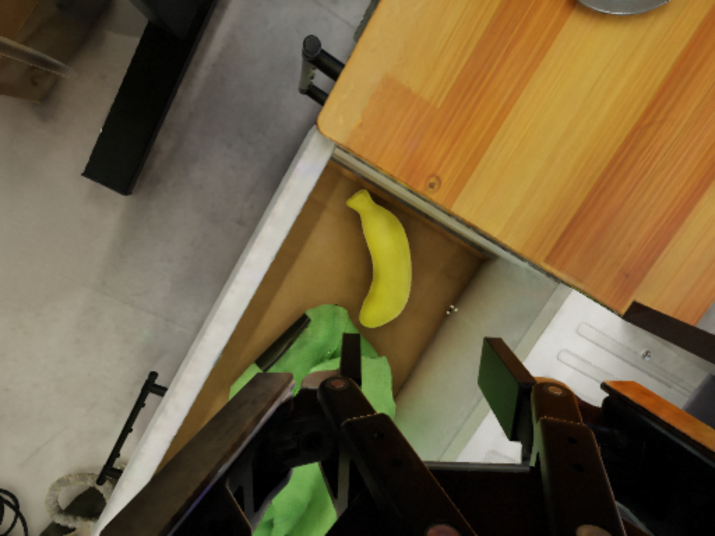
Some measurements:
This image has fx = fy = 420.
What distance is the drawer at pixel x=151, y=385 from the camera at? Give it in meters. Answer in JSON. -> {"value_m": 0.625}
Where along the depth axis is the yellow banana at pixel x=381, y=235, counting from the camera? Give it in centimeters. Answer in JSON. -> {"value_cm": 26.2}
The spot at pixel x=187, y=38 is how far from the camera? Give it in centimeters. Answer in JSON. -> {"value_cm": 62.7}
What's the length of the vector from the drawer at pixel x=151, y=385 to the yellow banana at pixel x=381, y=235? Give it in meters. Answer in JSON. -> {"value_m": 0.525}
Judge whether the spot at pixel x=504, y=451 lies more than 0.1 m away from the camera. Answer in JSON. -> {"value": true}
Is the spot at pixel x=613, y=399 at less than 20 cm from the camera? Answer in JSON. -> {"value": true}
